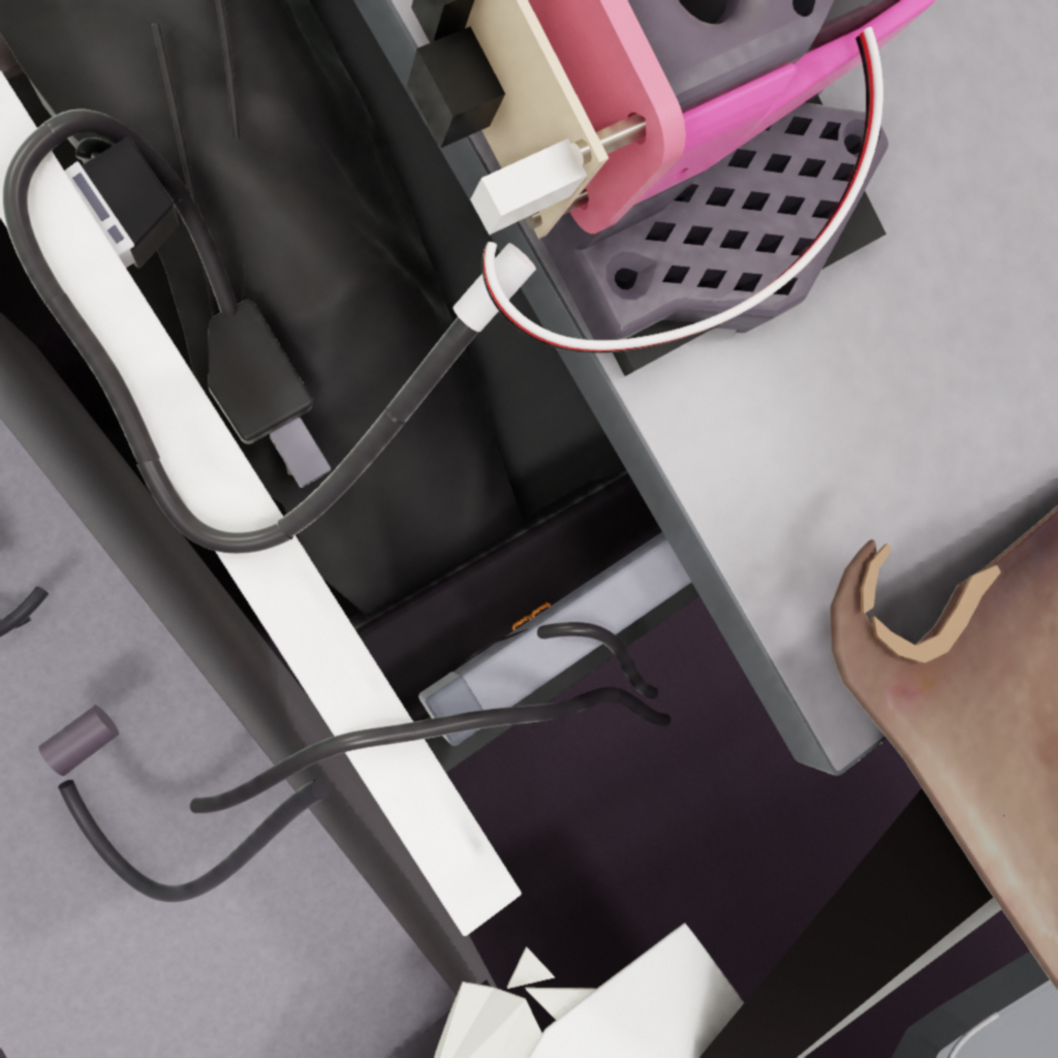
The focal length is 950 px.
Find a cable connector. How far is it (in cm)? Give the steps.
Pixel: (262, 395)
Edge pixels: (213, 316), (313, 481)
Size in pixels = √((313 - 213)² + (481 - 316)²) = 193 px
Real size ≈ 4.7 cm
Distance from the camera = focal length · real size / size in pixels = 950 · 4.7 / 193 = 23.1 cm
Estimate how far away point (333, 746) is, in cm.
20.3
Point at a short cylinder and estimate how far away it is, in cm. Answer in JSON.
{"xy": [79, 733], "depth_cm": 32.3}
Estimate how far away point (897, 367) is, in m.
0.246
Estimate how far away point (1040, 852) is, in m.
0.210
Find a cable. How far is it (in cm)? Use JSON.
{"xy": [555, 711], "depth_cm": 22.6}
